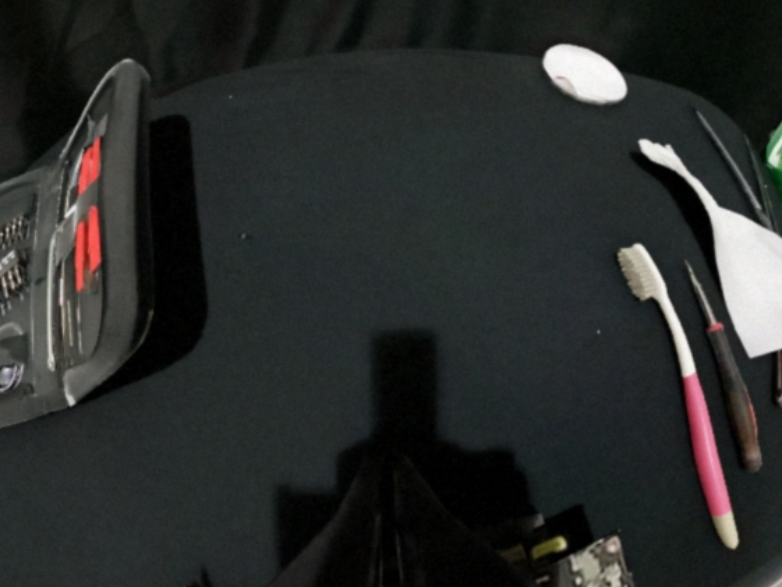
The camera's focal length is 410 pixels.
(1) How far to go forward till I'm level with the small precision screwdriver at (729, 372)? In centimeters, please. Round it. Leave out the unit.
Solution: 6
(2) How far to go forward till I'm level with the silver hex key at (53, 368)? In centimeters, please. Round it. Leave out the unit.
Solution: 6
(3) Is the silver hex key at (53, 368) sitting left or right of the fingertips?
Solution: left
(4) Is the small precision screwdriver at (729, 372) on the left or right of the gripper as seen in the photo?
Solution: right
